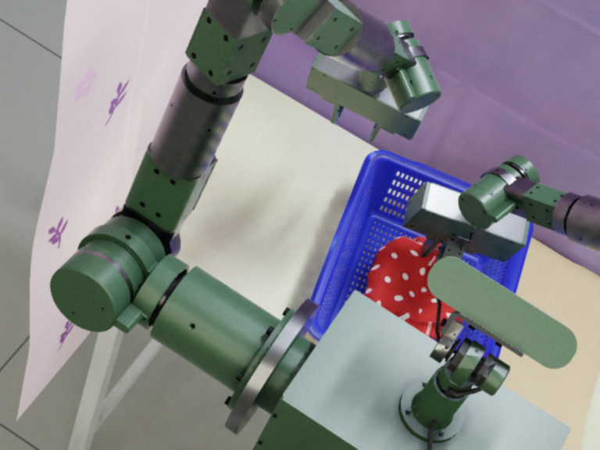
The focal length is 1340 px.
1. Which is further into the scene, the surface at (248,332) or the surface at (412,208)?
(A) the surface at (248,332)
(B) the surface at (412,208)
B
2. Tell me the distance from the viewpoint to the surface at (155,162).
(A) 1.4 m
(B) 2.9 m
A
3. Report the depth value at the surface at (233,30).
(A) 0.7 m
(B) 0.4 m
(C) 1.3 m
C
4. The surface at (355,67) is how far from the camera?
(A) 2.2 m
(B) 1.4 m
B
